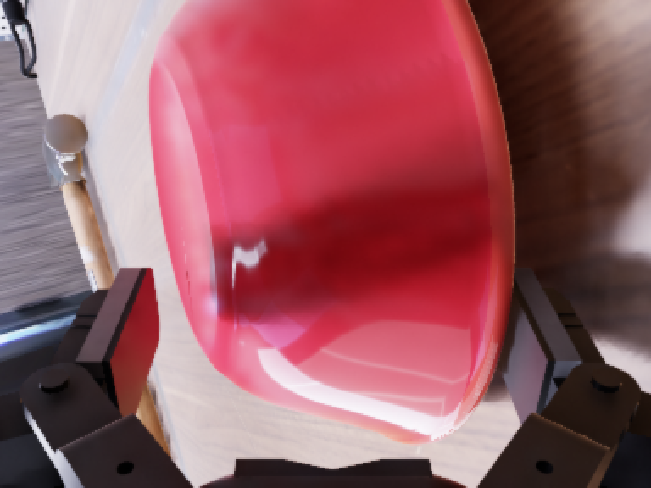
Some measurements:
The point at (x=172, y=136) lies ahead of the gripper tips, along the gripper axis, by 0.034 m.
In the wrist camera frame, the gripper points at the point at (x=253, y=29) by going up.
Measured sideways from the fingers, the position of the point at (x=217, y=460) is 0.075 m to the left.
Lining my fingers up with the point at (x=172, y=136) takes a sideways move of 0.042 m to the left.
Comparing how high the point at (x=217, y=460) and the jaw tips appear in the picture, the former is lower.
